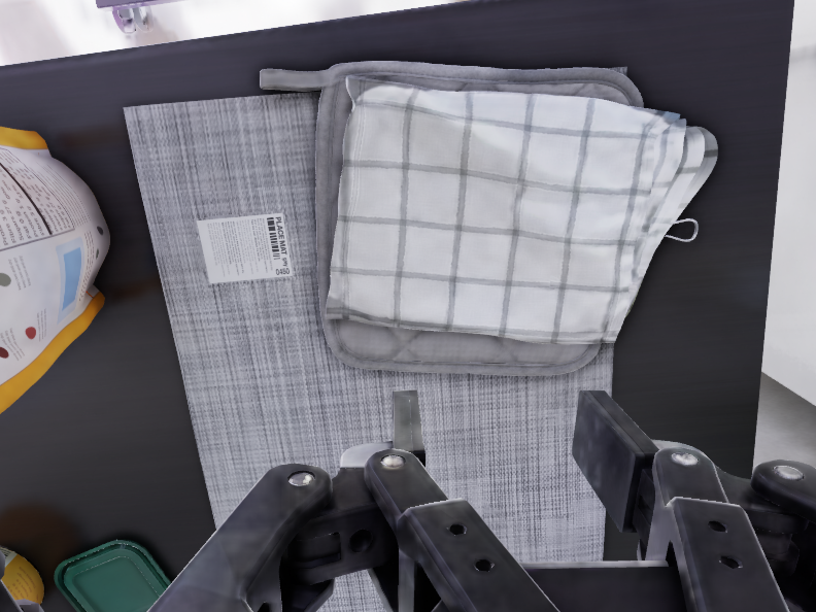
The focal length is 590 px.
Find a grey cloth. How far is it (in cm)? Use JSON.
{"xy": [488, 354], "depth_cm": 43.8}
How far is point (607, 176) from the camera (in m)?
0.391
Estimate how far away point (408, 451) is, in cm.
13.0
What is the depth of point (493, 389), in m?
0.459
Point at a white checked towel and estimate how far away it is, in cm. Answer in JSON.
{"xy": [451, 179], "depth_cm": 39.1}
